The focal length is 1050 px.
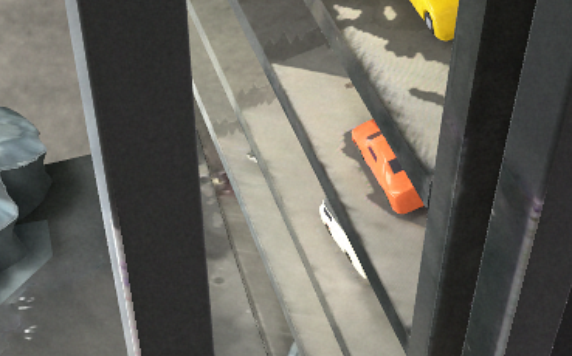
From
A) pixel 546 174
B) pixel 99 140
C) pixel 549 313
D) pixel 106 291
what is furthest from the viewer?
pixel 106 291

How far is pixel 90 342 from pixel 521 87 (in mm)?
563

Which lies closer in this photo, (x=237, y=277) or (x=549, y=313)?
(x=549, y=313)

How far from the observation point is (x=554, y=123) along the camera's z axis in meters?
0.335

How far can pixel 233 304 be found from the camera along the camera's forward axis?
0.865 meters

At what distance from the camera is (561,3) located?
1.033 feet

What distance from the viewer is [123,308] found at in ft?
1.113

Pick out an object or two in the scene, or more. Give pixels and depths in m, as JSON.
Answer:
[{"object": "black barred gate", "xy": [524, 280], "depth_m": 0.386}]

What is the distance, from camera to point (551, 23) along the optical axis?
323 millimetres

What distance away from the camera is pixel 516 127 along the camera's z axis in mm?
359

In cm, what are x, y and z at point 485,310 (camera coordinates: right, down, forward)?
(8.0, 5.3, 41.9)

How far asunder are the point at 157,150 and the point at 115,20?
0.044m

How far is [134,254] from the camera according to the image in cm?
30.5

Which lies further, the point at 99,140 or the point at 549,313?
the point at 549,313

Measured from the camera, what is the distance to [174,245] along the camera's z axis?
309mm

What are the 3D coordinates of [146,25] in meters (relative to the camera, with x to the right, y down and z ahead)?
(-0.033, -0.037, 0.253)

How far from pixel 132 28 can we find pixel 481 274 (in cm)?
21.2
